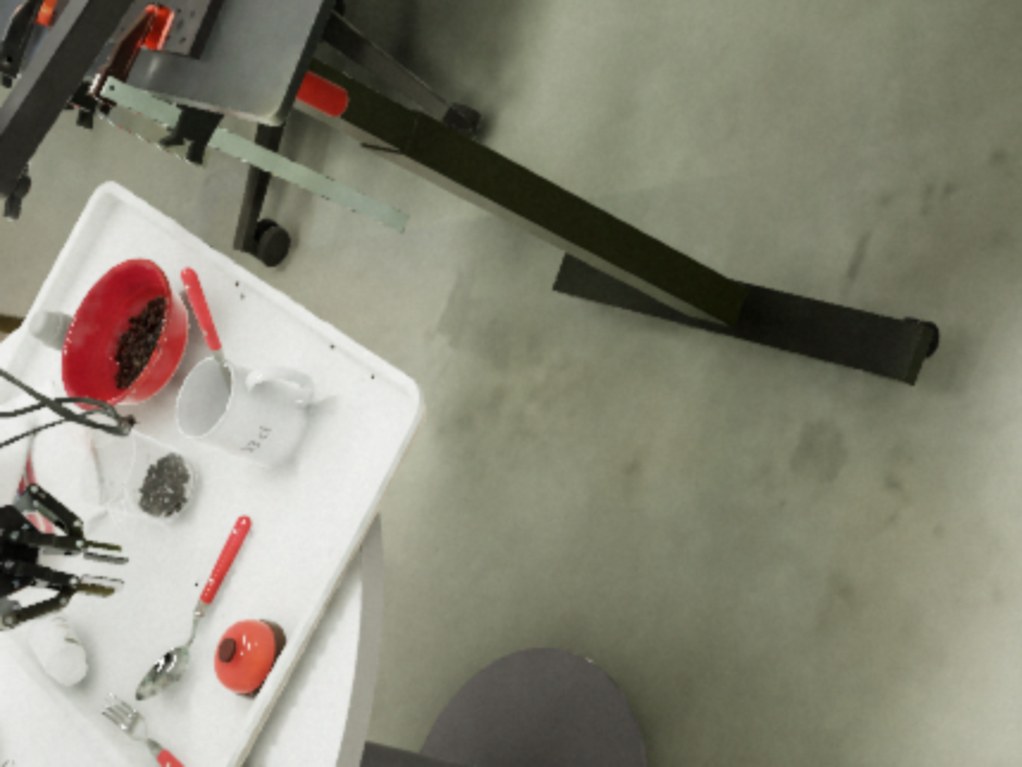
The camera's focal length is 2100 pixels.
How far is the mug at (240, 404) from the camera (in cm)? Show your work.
Actual size ≈ 12.4 cm
Opposite edges: (182, 385), (309, 428)
Apparent size = √((309 - 182)² + (428 - 385)²) = 134 px
Depth = focal length · actual size / apparent size = 2100 · 12.4 / 134 = 194.3 cm
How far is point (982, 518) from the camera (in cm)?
235.0
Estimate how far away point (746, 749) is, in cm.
243.0
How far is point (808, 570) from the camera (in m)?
2.469
